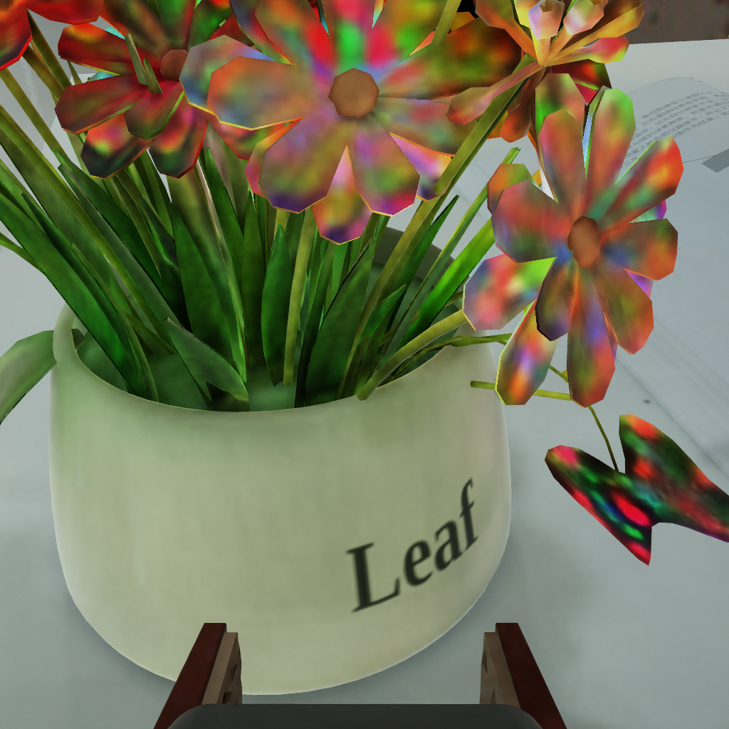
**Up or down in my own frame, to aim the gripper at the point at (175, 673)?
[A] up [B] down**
[B] down

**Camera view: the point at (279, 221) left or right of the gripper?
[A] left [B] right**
[A] left

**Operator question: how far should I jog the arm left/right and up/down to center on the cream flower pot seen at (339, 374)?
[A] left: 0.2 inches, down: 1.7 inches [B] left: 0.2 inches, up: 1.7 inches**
[B] left: 0.2 inches, up: 1.7 inches

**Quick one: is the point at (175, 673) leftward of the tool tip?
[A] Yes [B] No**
[A] Yes

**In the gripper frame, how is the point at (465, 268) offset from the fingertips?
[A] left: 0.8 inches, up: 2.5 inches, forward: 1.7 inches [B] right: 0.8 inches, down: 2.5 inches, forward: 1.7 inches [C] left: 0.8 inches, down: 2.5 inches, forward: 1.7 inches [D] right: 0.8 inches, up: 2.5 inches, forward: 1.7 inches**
[D] right: 0.8 inches, up: 2.5 inches, forward: 1.7 inches

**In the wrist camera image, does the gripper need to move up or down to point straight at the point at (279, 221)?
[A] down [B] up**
[B] up

